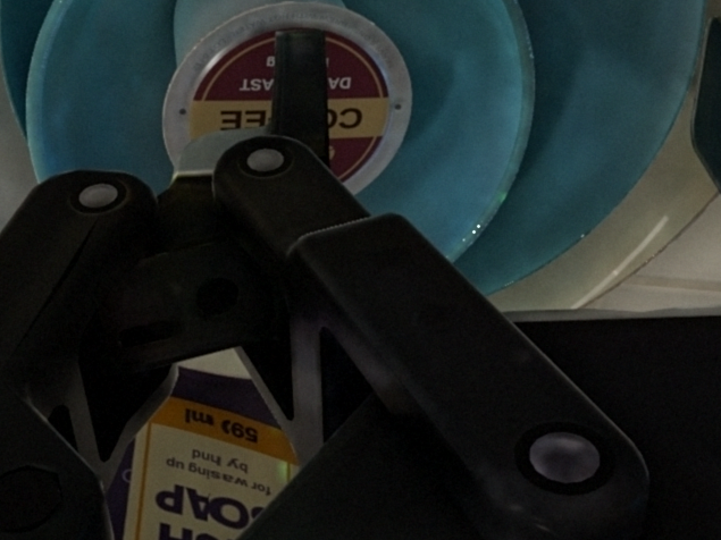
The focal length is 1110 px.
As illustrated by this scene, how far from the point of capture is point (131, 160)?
0.251m

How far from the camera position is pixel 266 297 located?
0.127m

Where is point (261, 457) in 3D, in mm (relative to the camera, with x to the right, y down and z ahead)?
(-27, 50, 298)

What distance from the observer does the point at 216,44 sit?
20.7cm

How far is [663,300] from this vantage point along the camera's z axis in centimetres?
34.0

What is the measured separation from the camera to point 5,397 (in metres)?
0.091

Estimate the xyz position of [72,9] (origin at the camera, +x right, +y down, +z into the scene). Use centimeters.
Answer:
(-5.7, -5.1, 21.4)

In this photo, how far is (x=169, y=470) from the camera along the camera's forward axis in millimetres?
280

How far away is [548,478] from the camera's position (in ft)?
0.254

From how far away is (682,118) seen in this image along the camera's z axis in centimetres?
28.0

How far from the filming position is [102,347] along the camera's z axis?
4.85 inches
